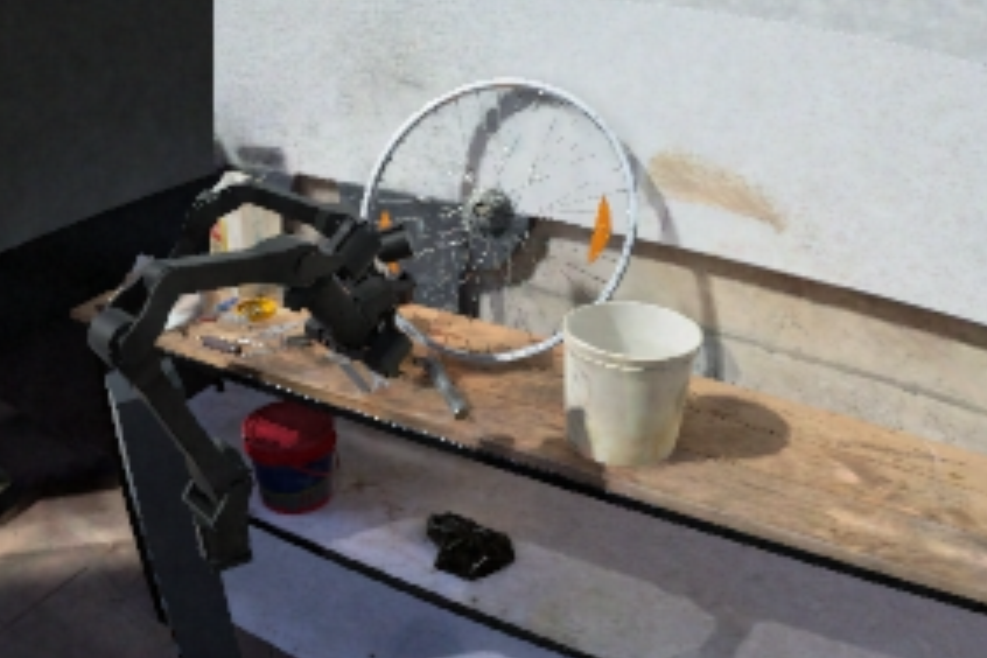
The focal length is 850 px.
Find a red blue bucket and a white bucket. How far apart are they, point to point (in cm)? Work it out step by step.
Red blue bucket: at (306, 477), depth ≈ 174.9 cm
White bucket: at (628, 421), depth ≈ 131.7 cm
Gap across the image ≈ 69.8 cm
Depth gap = 174.9 − 131.7 = 43.2 cm
Straight-line distance = √(gap across the image² + depth gap²) = √(69.8² + 43.2²) = 82.1 cm
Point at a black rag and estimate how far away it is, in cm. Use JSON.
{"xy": [495, 551], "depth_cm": 172.9}
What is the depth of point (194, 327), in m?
1.675
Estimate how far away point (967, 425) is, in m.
1.617
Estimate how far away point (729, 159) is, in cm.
152.1
